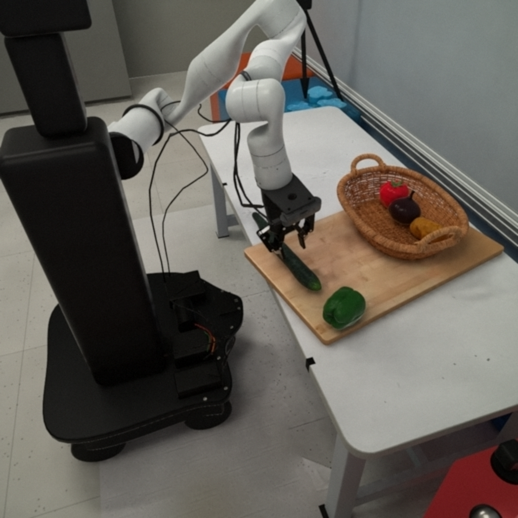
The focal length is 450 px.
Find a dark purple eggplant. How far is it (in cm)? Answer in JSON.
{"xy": [405, 207], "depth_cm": 116.5}
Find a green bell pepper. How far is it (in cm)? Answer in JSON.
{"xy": [345, 298], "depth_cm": 92.4}
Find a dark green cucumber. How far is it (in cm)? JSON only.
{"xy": [298, 271], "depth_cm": 104.5}
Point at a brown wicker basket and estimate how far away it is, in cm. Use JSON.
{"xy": [375, 236], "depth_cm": 106.7}
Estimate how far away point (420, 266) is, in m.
1.098
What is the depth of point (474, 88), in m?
1.415
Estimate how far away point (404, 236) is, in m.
1.179
